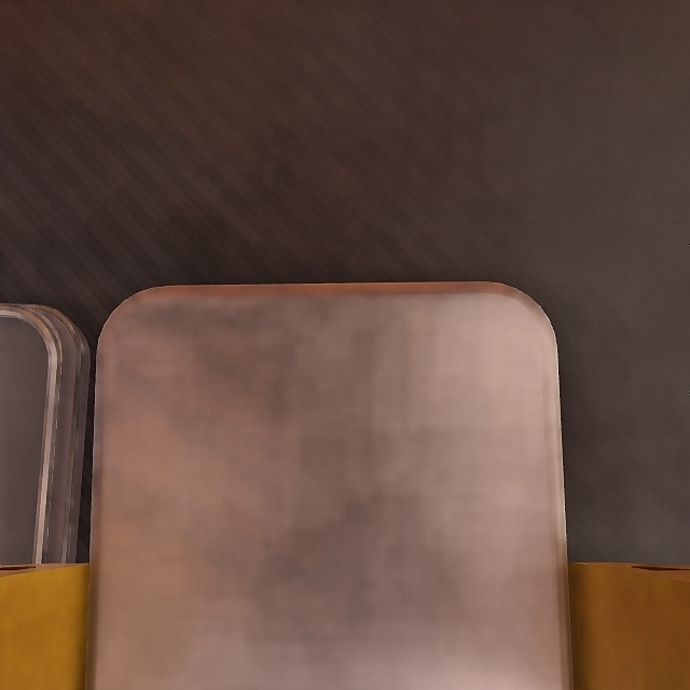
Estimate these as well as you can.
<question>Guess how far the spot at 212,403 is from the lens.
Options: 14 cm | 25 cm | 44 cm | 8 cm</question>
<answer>8 cm</answer>
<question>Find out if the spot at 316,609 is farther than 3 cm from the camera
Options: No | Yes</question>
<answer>Yes</answer>
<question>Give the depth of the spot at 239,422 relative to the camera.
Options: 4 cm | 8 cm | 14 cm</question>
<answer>8 cm</answer>
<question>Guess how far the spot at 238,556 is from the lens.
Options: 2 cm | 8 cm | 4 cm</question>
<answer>8 cm</answer>
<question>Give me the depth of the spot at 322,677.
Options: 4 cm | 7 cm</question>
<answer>7 cm</answer>
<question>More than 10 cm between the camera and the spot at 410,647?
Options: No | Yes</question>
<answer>No</answer>
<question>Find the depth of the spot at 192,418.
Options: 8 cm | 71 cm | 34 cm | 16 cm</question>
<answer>8 cm</answer>
